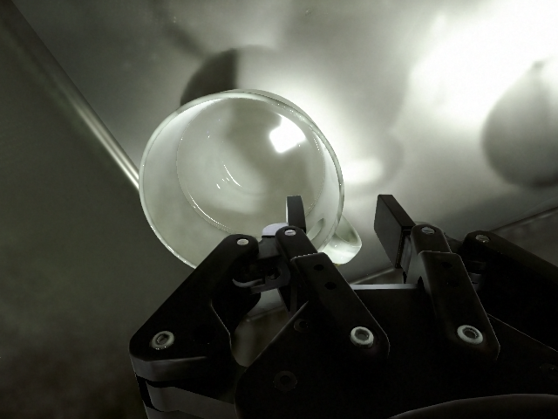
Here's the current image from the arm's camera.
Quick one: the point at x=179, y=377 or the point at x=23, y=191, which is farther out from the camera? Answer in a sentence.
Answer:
In this photo, of the point at x=23, y=191 and the point at x=179, y=377, the more distant one is the point at x=23, y=191.
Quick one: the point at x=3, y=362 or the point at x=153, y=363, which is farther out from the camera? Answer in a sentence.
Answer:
In this photo, of the point at x=153, y=363 and the point at x=3, y=362, the more distant one is the point at x=3, y=362.
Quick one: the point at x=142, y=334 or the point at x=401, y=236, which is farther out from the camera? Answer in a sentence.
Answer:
In this photo, of the point at x=401, y=236 and the point at x=142, y=334, the more distant one is the point at x=401, y=236.
